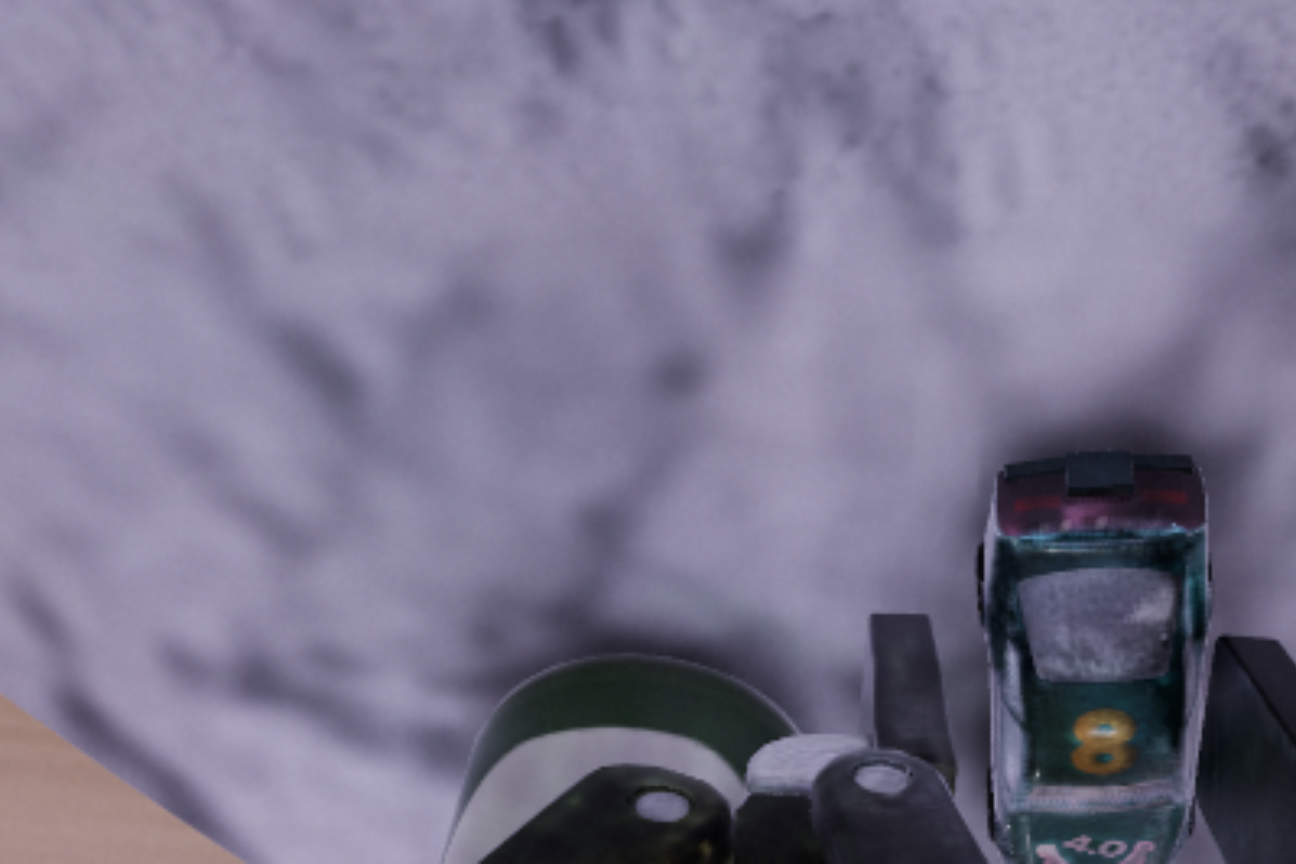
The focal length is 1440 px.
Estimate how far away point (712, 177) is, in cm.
14.9
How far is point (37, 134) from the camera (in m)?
0.15
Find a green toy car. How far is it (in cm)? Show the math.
Pixel: (1080, 553)
Opposite edges: (988, 656), (1204, 656)
Span in pixels = 1204 - 988 = 216 px
Actual span: about 2.5 cm
Distance from the camera = focal length * actual span / span in pixels = 1440 * 2.5 / 216 = 16.7 cm
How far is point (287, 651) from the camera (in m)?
0.20
